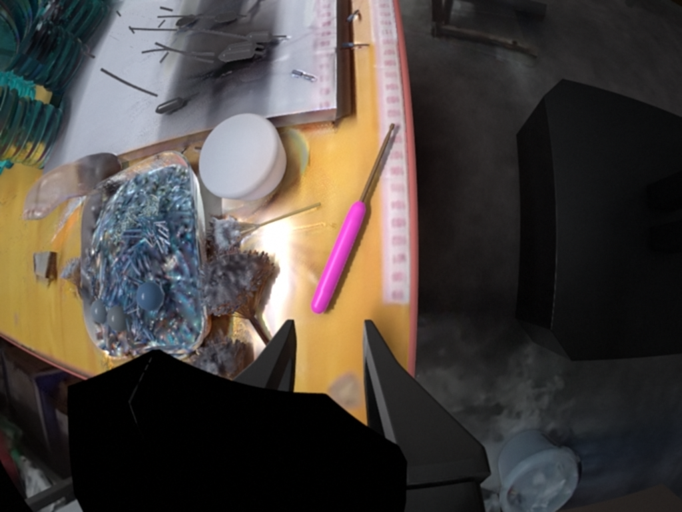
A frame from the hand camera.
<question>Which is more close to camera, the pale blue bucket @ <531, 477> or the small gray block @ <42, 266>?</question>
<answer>small gray block</answer>
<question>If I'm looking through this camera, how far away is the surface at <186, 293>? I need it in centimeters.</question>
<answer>18.3</answer>
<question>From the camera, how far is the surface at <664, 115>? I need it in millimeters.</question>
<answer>457</answer>
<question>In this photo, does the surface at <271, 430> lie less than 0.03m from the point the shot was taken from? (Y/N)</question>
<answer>Y.</answer>
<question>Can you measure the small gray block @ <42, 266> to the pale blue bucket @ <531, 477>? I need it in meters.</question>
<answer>1.023</answer>
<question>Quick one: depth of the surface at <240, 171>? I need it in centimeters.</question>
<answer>16.9</answer>
